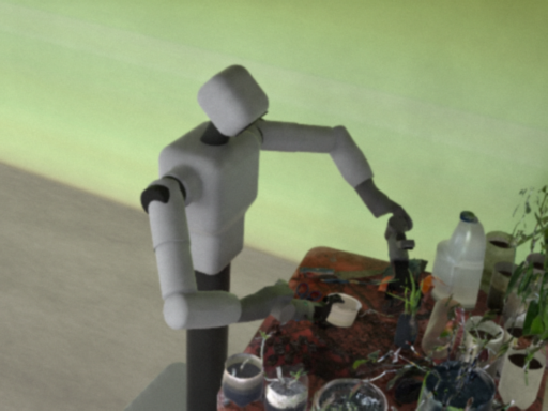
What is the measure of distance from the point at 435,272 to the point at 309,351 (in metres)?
0.485

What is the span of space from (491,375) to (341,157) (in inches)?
30.69

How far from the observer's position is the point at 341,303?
2.428 m

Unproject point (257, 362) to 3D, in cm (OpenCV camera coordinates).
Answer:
(-4.2, 40.2, 210.9)

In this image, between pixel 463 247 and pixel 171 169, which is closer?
pixel 171 169

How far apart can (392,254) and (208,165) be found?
66.5 cm

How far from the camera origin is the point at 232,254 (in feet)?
7.684

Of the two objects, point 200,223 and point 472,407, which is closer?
point 472,407

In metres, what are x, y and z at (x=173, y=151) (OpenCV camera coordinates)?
(-0.259, -0.140, 2.135)

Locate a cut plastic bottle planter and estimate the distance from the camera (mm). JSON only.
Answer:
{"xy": [283, 392], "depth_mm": 2031}

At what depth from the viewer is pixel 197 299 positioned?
1.920 meters

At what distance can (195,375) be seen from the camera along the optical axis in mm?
2548

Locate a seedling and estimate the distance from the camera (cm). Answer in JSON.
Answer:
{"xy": [409, 330], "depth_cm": 228.6}

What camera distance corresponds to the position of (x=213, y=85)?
6.704 ft

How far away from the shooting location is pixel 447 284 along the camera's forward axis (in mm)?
2444

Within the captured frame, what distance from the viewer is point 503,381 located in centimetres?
211.6

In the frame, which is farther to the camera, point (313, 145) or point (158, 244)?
point (313, 145)

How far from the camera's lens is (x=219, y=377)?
8.415 feet

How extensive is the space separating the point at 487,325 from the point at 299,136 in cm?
76.1

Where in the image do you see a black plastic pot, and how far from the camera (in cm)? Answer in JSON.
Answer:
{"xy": [452, 382], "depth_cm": 196.2}
